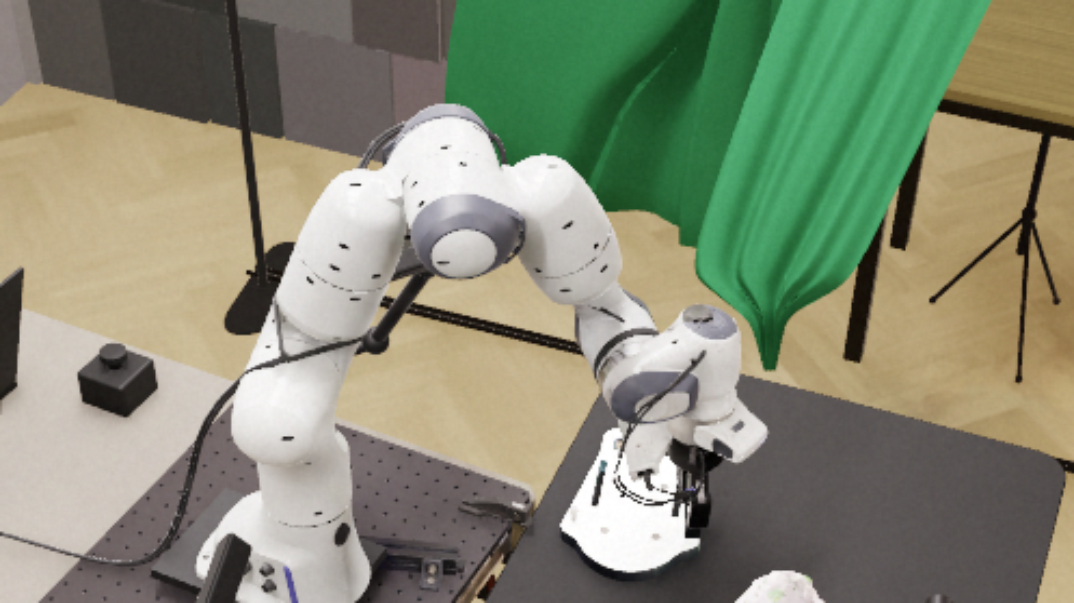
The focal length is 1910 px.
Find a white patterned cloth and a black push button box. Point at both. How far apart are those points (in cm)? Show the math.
White patterned cloth: pixel (761, 599), depth ≈ 216.5 cm
Black push button box: pixel (106, 387), depth ≈ 271.3 cm
Offset across the image ≈ 94.5 cm
Depth offset = 271.3 - 216.5 = 54.8 cm
Total distance = sqrt(offset across the image^2 + depth offset^2) = sqrt(94.5^2 + 54.8^2) = 109.2 cm
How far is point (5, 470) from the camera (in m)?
2.649
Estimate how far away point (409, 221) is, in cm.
203.5
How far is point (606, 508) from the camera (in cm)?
262.2
